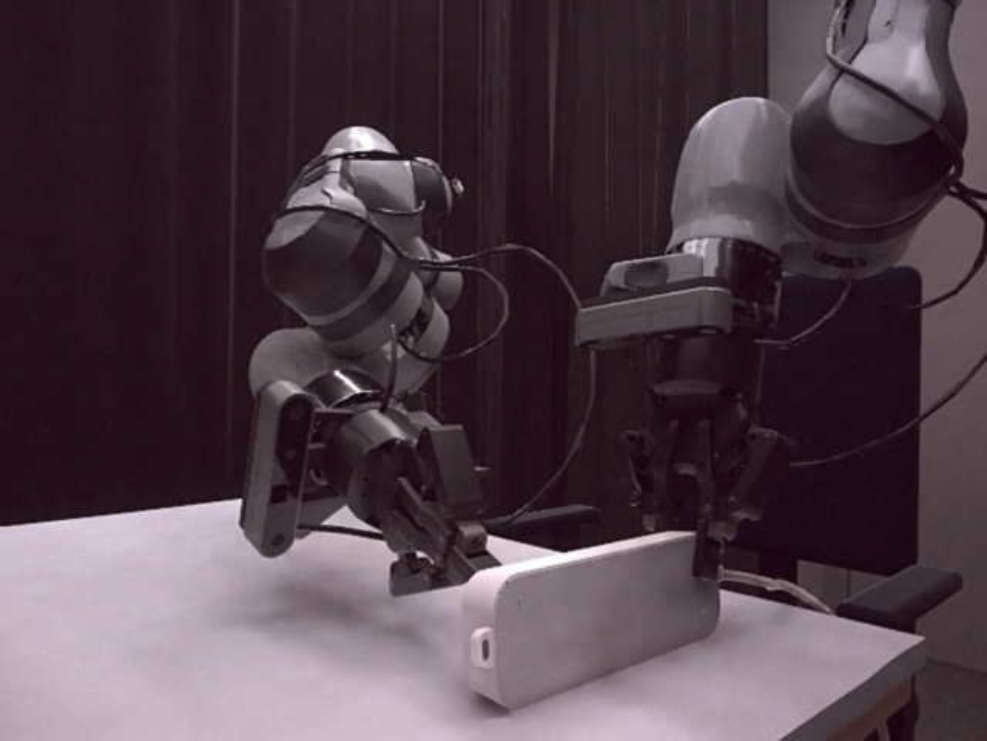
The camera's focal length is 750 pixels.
The white power strip measures 73 mm across.
The real-world distance between the white power cord near (815, 602) and the white power strip near (526, 655) is approximately 288 mm.
